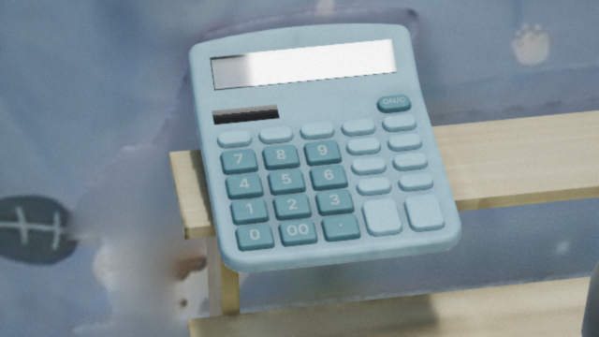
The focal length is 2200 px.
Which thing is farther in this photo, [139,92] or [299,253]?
[139,92]

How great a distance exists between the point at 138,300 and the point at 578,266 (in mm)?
270

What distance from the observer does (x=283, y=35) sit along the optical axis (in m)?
1.18

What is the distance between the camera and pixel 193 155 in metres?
1.17

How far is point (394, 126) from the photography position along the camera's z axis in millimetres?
1147

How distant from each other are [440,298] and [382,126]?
0.10m

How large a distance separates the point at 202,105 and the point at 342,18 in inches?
3.98

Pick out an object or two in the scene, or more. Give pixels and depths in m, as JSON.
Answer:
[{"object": "light blue calculator", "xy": [343, 190], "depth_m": 1.115}]

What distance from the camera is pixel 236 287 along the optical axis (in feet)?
3.75

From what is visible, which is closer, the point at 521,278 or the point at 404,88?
the point at 404,88

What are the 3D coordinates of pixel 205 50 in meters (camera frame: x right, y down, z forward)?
(-0.050, -0.063, 1.168)

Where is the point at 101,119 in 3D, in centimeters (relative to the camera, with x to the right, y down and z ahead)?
(-10.8, -2.7, 120.4)

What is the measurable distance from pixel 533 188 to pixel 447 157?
52 mm

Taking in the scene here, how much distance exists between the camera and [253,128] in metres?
1.15

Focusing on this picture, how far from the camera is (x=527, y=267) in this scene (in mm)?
1322

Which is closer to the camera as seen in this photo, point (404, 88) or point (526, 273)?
point (404, 88)

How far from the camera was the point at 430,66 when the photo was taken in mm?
1227

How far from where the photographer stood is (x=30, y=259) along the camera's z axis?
4.054 feet
